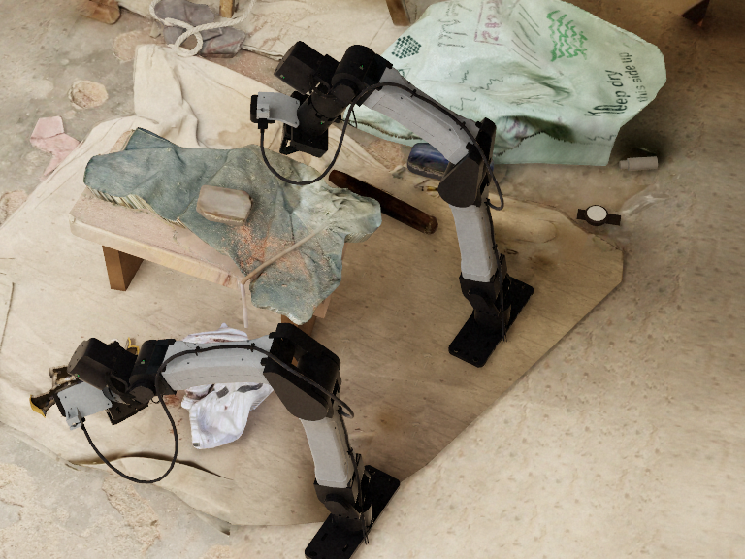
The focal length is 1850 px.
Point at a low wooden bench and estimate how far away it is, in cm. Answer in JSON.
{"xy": [103, 217], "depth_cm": 311.1}
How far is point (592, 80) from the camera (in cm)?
352.4
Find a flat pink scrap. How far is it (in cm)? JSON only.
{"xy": [52, 137], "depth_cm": 352.8}
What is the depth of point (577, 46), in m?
3.542
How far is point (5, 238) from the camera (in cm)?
336.2
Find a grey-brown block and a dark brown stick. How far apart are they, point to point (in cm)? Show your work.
Grey-brown block: at (235, 204), depth ≈ 303.9 cm
Dark brown stick: at (401, 214), depth ≈ 338.5 cm
Difference in the image plane ≈ 27.7 cm
Depth difference = 338.5 − 303.9 = 34.6 cm
Distance = √(difference in the image plane² + depth difference²) = √(27.7² + 34.6²) = 44.3 cm
